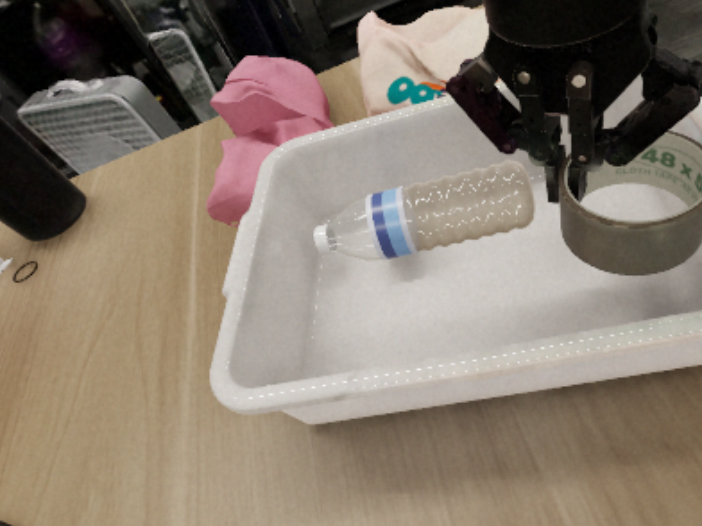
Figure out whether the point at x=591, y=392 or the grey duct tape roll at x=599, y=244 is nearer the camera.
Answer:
the grey duct tape roll at x=599, y=244
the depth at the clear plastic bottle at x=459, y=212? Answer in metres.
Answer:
Its depth is about 0.382 m.
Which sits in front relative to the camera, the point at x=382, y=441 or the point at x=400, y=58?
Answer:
The point at x=382, y=441 is the nearer one.
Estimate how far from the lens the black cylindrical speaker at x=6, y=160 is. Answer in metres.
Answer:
I'd say 0.629 m.
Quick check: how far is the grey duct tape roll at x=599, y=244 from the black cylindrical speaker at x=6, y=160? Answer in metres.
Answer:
roughly 0.676 m
